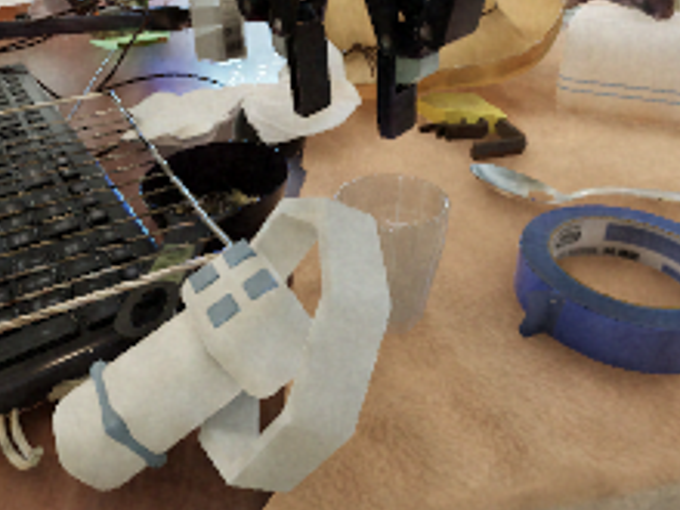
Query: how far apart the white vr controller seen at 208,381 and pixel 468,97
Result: approximately 40.1 cm
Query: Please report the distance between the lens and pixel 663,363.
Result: approximately 25.0 cm
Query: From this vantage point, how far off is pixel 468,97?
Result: approximately 51.6 cm
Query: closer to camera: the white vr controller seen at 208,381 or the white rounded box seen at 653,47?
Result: the white vr controller
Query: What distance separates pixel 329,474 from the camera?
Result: approximately 21.9 cm
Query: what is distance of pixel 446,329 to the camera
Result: approximately 27.9 cm
